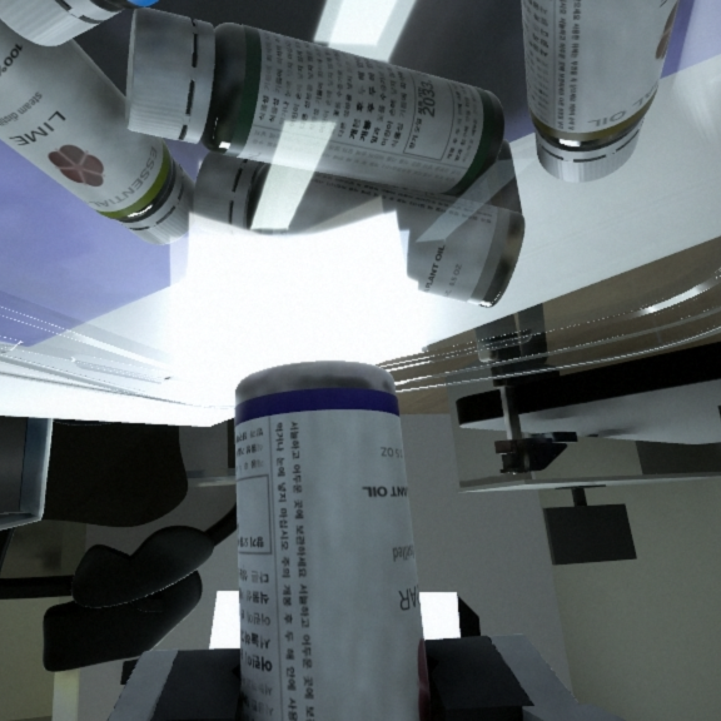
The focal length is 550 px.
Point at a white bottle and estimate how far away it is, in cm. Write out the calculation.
Location: (304, 426)
Edge pixels: (238, 544), (412, 539)
Span in pixels = √((412 − 238)² + (544 − 539)²) = 174 px
Actual span ≈ 2.2 cm
Distance from the camera = focal length × actual span ÷ span in pixels = 550 × 2.2 ÷ 174 = 7.0 cm
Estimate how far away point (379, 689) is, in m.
0.060
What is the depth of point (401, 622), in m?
0.064
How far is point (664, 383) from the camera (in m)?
0.387
